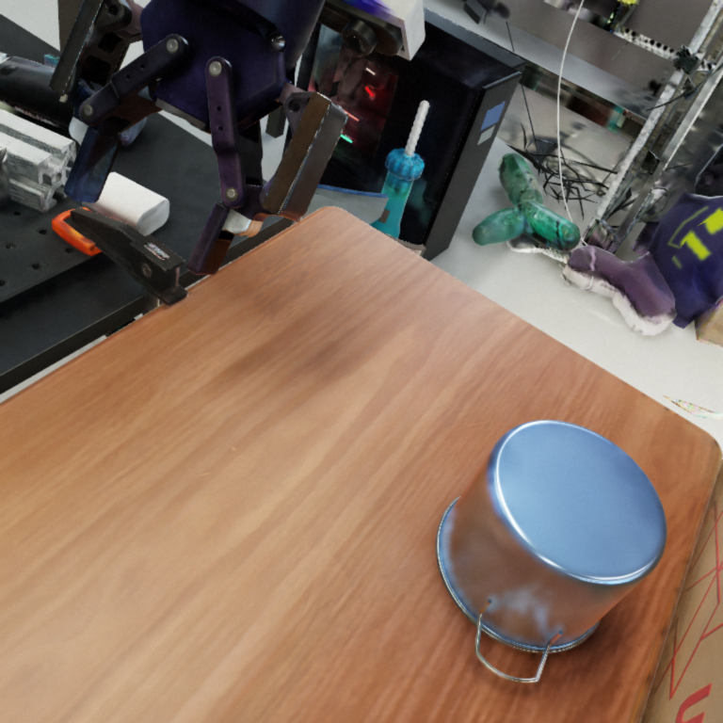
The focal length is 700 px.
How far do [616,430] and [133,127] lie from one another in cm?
44.3

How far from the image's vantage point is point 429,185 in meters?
1.721

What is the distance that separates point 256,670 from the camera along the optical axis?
0.304 metres

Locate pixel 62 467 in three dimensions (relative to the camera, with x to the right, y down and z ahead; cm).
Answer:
(-14.7, 5.2, 34.7)

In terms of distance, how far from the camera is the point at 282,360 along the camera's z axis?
17.11 inches

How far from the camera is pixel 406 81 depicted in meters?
1.625

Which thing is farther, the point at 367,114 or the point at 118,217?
the point at 367,114

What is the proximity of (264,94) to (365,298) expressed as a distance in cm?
19.0

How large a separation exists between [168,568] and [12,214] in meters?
0.286

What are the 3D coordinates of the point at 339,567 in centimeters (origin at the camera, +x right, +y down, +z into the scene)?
(-1.1, 10.2, 34.8)

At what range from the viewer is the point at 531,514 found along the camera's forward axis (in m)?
0.311

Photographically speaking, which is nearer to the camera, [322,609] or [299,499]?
[322,609]

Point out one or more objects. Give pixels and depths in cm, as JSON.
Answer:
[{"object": "silver pot", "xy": [593, 542], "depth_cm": 30.9}]

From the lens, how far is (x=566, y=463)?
0.337 metres

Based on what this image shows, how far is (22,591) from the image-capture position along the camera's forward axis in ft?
0.990

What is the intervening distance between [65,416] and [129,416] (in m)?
0.032

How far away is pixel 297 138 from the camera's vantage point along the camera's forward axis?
0.324 metres

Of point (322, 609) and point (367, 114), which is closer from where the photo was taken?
point (322, 609)
